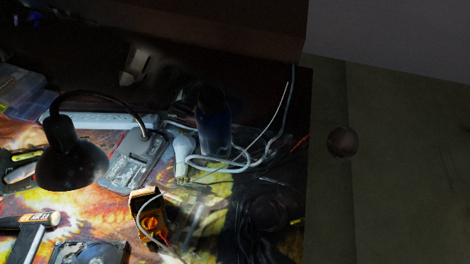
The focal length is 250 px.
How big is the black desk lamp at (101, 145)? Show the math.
Physical size ≈ 27.8 cm
Opposite edges: (46, 137), (158, 154)
Apparent size = √((158 - 46)² + (154 - 137)²) = 113 px
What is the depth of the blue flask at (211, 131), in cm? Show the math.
Physical size ≈ 8.1 cm
Opposite edges: (198, 133), (231, 130)
Apparent size = √((231 - 198)² + (133 - 130)²) = 33 px
Distance = focal length × physical size / apparent size = 250 × 8.1 / 33 = 61.4 cm
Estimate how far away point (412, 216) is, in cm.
147.9
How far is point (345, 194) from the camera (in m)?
1.51
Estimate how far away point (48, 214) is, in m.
0.58
